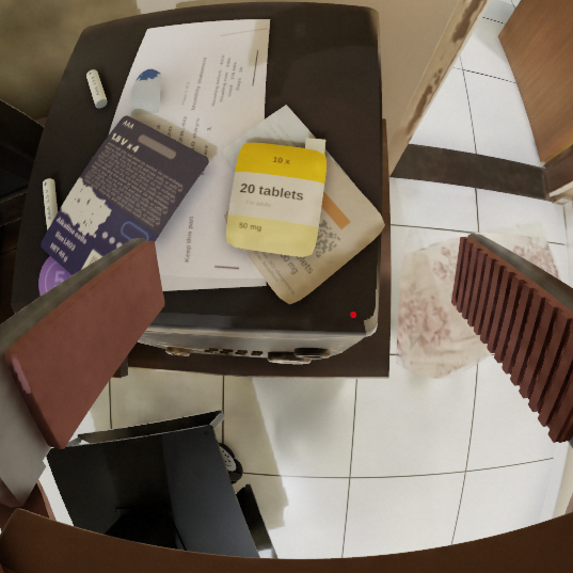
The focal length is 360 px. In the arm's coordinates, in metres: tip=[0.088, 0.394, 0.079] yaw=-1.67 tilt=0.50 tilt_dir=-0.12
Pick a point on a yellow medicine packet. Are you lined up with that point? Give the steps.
Yellow medicine packet: at (289, 190)
Where the gripper would land: (306, 289)
Gap right in the picture ≈ -0.009 m
Gap up in the picture ≈ 0.060 m
Picture right, in the arm's axes = (cos(yaw), sin(yaw)) = (cos(-1.67), sin(-1.67)) = (-0.099, -0.995)
Picture up, in the arm's axes = (-sin(yaw), cos(yaw)) = (0.995, -0.099)
Move = gap right · picture right + gap up · picture up = -0.009 · (-0.099, -0.995) + 0.060 · (0.995, -0.099) = (0.061, 0.003) m
New position = tip + move = (0.088, 0.394) + (0.061, 0.003) = (0.149, 0.397) m
Length of the move = √(0.061² + 0.003²) = 0.061 m
Lined up (within 0.02 m)? 0.061 ≥ 0.02, so no
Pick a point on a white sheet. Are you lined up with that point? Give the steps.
White sheet: at (186, 284)
Where the gripper would land: (306, 289)
Gap right in the picture ≈ -0.077 m
Gap up in the picture ≈ 0.004 m
Picture right, in the arm's axes = (cos(yaw), sin(yaw)) = (cos(-1.67), sin(-1.67)) = (-0.099, -0.995)
Picture up, in the arm's axes = (-sin(yaw), cos(yaw)) = (0.995, -0.099)
Move = gap right · picture right + gap up · picture up = -0.077 · (-0.099, -0.995) + 0.004 · (0.995, -0.099) = (0.012, 0.076) m
New position = tip + move = (0.088, 0.394) + (0.012, 0.076) = (0.100, 0.470) m
Length of the move = √(0.012² + 0.076²) = 0.077 m
Lined up (within 0.02 m)? 0.077 ≥ 0.02, so no
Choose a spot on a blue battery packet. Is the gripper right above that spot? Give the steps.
Blue battery packet: at (112, 207)
Where the gripper would land: (306, 289)
Gap right in the picture ≈ -0.130 m
Gap up in the picture ≈ 0.055 m
Picture right, in the arm's axes = (cos(yaw), sin(yaw)) = (cos(-1.67), sin(-1.67)) = (-0.099, -0.995)
Picture up, in the arm's axes = (-sin(yaw), cos(yaw)) = (0.995, -0.099)
Move = gap right · picture right + gap up · picture up = -0.130 · (-0.099, -0.995) + 0.055 · (0.995, -0.099) = (0.068, 0.124) m
New position = tip + move = (0.088, 0.394) + (0.068, 0.124) = (0.156, 0.518) m
Length of the move = √(0.068² + 0.124²) = 0.141 m
Lined up (within 0.02 m)? 0.141 ≥ 0.02, so no
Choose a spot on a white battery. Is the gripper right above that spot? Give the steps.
White battery: at (50, 194)
Where the gripper would land: (306, 289)
Gap right in the picture ≈ -0.195 m
Gap up in the picture ≈ 0.075 m
Picture right, in the arm's axes = (cos(yaw), sin(yaw)) = (cos(-1.67), sin(-1.67)) = (-0.099, -0.995)
Picture up, in the arm's axes = (-sin(yaw), cos(yaw)) = (0.995, -0.099)
Move = gap right · picture right + gap up · picture up = -0.195 · (-0.099, -0.995) + 0.075 · (0.995, -0.099) = (0.094, 0.187) m
New position = tip + move = (0.088, 0.394) + (0.094, 0.187) = (0.182, 0.581) m
Length of the move = √(0.094² + 0.187²) = 0.209 m
Lined up (within 0.02 m)? 0.209 ≥ 0.02, so no
